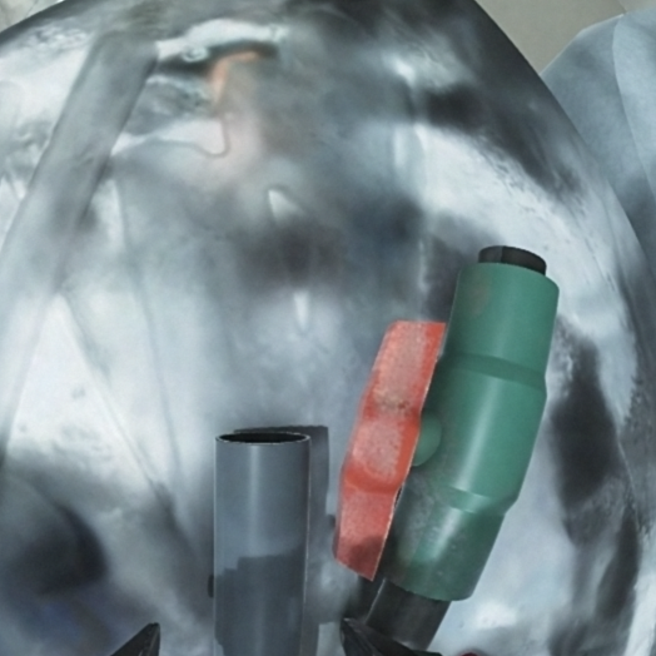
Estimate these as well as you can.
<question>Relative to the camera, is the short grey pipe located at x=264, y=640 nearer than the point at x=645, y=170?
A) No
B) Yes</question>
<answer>B</answer>
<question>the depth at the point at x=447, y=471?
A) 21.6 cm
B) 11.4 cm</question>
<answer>B</answer>
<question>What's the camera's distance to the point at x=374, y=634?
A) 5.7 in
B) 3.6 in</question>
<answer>B</answer>
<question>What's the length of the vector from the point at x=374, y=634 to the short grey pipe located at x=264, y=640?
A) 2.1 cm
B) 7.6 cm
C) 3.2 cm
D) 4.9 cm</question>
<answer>C</answer>
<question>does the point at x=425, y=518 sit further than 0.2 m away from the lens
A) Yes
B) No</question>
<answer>B</answer>
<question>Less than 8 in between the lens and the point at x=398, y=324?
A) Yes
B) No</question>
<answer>A</answer>
